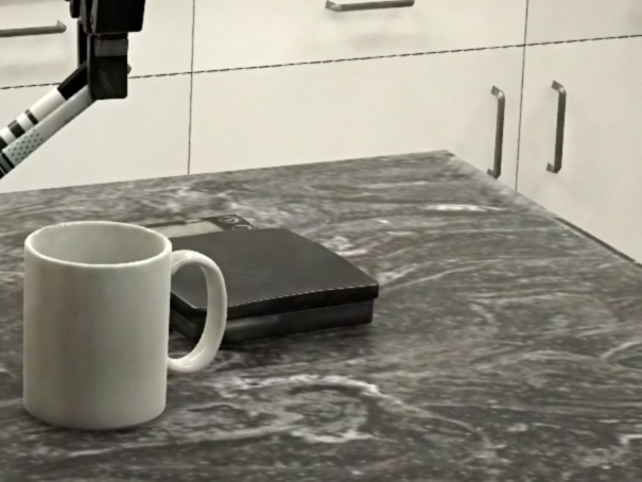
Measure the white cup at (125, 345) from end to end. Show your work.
Real size ≈ 12.0 cm
Opposite edges: (125, 223), (125, 428)
Apparent size = 428 − 223 = 205 px
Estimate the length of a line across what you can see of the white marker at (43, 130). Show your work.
Real size ≈ 5.7 cm
Opposite edges: (8, 158), (88, 95)
Apparent size = √((88 − 8)² + (158 − 95)²) = 102 px
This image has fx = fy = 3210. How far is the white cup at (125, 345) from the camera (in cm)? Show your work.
Depth = focal length × real size / apparent size = 3210 × 12.0 / 205 = 187.9 cm
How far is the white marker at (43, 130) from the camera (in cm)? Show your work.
Depth = focal length × real size / apparent size = 3210 × 5.7 / 102 = 179.4 cm
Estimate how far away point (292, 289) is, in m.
1.914
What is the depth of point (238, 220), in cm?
208.1
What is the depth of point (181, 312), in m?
1.898
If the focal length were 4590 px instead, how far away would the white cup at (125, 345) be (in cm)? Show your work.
Depth = focal length × real size / apparent size = 4590 × 12.0 / 205 = 268.7 cm
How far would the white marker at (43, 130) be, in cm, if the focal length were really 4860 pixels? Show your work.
Depth = focal length × real size / apparent size = 4860 × 5.7 / 102 = 271.6 cm
